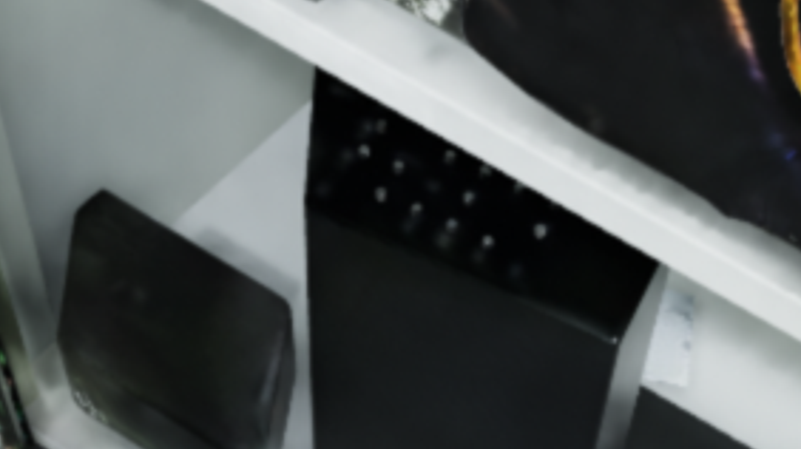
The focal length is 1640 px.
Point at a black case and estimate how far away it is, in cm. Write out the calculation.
Location: (146, 353)
Edges: (62, 284), (286, 420)
Span in pixels = √((286 - 62)² + (420 - 284)²) = 262 px
Physical span ≈ 15.3 cm
Distance from the camera = focal length · physical span / span in pixels = 1640 · 15.3 / 262 = 95.8 cm
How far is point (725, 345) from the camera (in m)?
1.093
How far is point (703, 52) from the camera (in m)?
0.469
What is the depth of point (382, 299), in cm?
84.6
